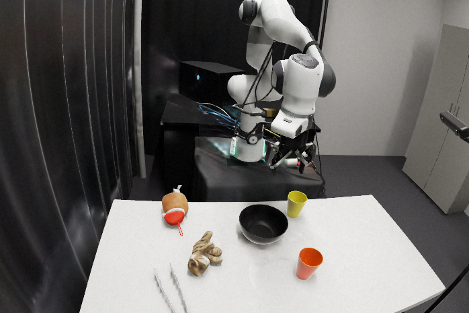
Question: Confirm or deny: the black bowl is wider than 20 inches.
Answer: Nope

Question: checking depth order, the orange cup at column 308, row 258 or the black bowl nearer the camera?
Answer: The orange cup

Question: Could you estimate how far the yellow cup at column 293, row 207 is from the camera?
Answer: 37.6 inches

